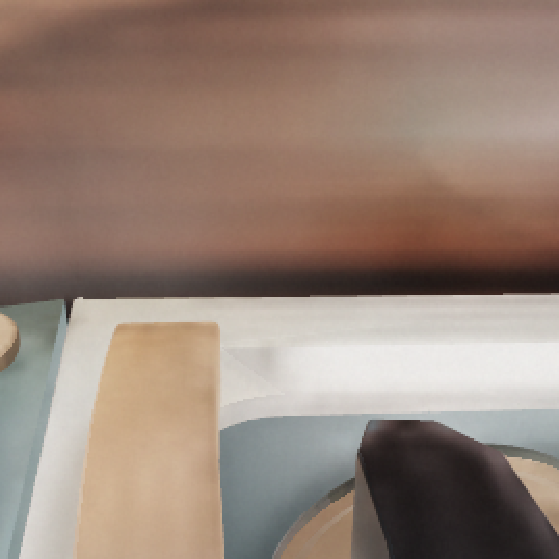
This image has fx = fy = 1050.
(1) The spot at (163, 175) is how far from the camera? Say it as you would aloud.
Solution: Twenty centimetres.
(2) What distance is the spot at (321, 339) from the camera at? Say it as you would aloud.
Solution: Twenty centimetres.
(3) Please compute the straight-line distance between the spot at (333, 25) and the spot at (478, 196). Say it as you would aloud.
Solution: Four centimetres.
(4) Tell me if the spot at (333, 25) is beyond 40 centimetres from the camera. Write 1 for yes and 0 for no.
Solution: 0
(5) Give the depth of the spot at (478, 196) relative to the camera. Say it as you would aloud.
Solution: Twenty-one centimetres.
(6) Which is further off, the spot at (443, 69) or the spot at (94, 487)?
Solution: The spot at (443, 69).
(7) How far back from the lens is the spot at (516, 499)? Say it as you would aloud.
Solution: Nine centimetres.
